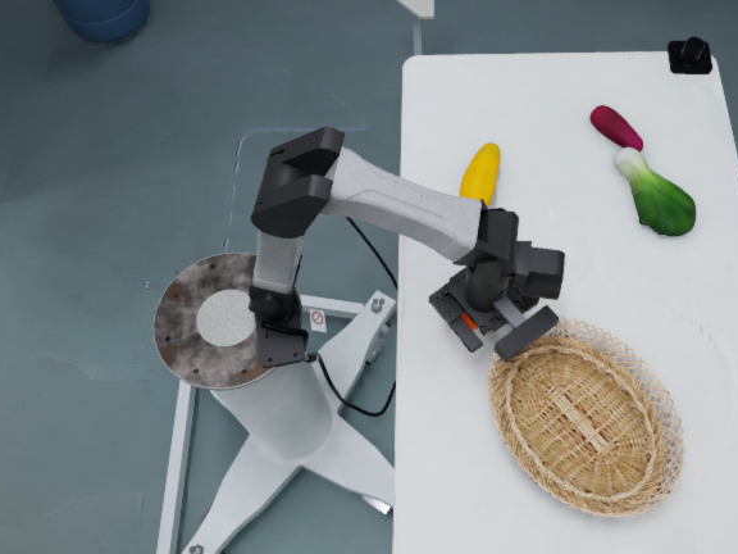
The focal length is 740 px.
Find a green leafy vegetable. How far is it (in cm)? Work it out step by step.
Position in the image: (652, 190)
Endpoints: (613, 165), (690, 231)
Apparent size = √((690 − 613)² + (231 − 165)²) = 101 px
True size ≈ 17.3 cm
Depth = focal length × true size / apparent size = 740 × 17.3 / 101 = 126.8 cm
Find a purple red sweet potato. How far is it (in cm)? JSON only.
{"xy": [625, 137], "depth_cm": 128.3}
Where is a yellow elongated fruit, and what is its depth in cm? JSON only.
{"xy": [481, 173], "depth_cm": 122.2}
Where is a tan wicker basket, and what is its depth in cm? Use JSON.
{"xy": [609, 430], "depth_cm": 108.3}
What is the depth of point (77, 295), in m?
2.053
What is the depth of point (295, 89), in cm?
235.3
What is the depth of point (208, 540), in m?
1.650
